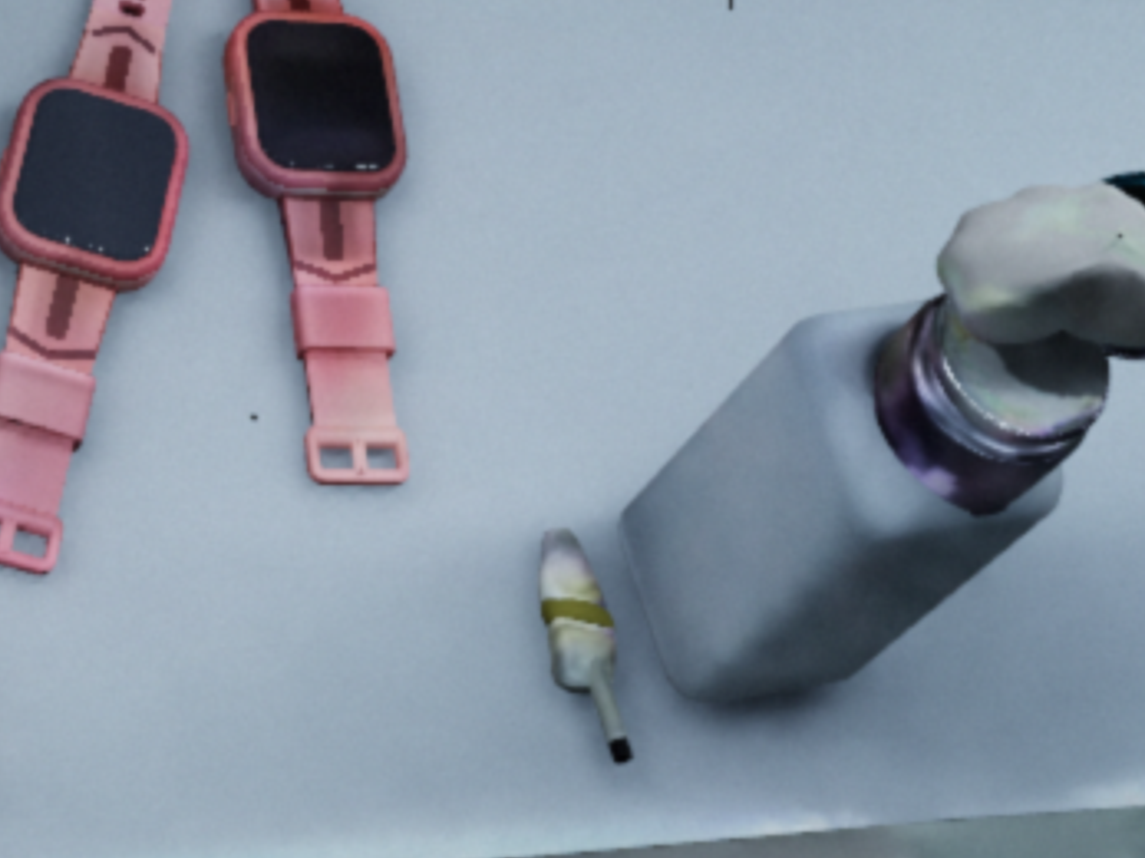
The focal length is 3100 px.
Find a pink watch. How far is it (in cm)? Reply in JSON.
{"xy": [74, 255], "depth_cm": 74.8}
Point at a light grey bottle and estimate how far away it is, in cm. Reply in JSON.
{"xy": [836, 523], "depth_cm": 66.3}
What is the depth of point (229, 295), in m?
0.769
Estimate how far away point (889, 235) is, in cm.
82.8
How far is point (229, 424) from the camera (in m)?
0.752
